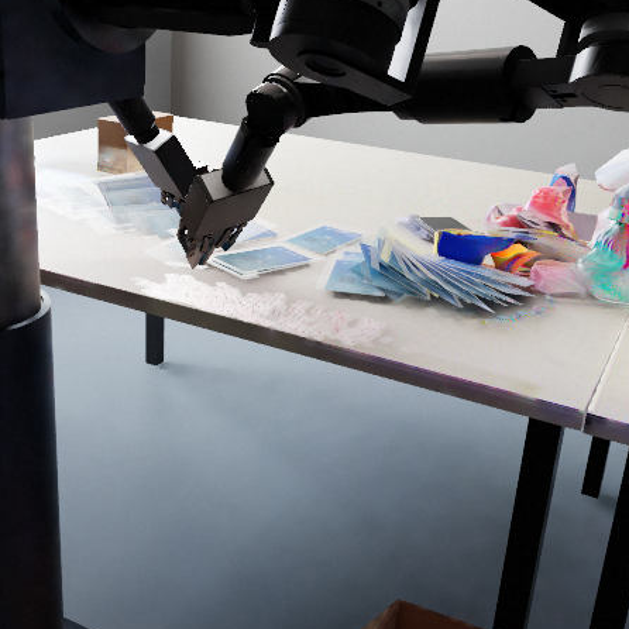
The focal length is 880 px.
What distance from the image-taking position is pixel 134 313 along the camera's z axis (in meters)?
3.042

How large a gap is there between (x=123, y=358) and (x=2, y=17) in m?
2.129

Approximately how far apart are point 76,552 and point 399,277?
1007 mm

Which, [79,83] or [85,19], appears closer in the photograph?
[85,19]

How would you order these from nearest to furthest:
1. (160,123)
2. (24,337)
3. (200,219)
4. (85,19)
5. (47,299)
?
(85,19)
(24,337)
(47,299)
(200,219)
(160,123)

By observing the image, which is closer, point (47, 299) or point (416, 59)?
point (416, 59)

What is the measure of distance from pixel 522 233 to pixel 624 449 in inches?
48.90

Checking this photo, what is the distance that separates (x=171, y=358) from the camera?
2.730 m

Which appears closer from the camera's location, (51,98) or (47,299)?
(51,98)

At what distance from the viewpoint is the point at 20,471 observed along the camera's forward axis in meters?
0.897

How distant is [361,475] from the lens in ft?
7.200

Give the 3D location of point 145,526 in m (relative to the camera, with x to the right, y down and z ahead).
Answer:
(-0.370, 0.465, 1.939)

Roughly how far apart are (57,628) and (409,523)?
1131 millimetres

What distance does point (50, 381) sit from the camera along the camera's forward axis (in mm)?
912

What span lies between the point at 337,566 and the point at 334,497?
25.3 centimetres

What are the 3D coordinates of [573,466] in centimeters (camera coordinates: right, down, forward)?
(66.5, 38.9, 231.4)

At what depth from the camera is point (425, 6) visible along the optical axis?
1.991ft

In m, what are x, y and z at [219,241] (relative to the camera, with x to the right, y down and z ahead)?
(-0.129, -0.098, 1.183)

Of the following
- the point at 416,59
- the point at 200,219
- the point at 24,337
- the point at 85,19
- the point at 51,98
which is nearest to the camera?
the point at 416,59

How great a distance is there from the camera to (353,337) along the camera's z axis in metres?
1.109

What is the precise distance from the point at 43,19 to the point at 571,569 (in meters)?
1.649

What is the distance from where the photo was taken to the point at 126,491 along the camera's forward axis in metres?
2.056

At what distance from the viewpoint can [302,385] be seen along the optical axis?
2625 millimetres
